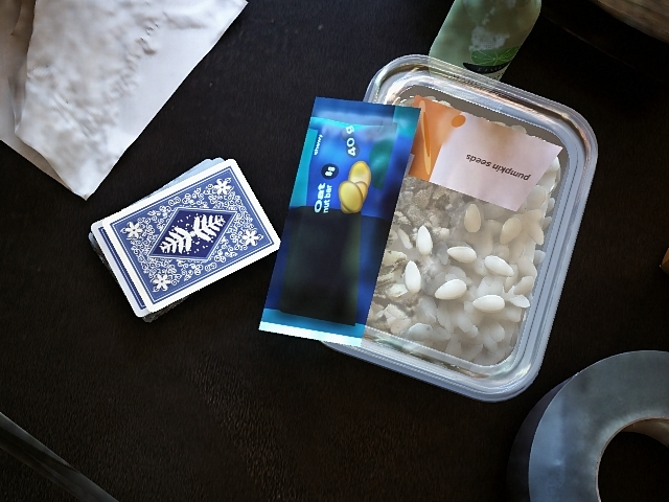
Compared with the snack bar seen at (352, 172), is the spot at (400, 9) farther from the camera? (yes/no)
Answer: yes
How far back from the lens is the playing card seen at (212, 219)? I need it in inches. Just the number.
Answer: 30.8
Give me the range from the camera to the spot at (491, 181). I need it in inches. Just the number.
Answer: 29.9
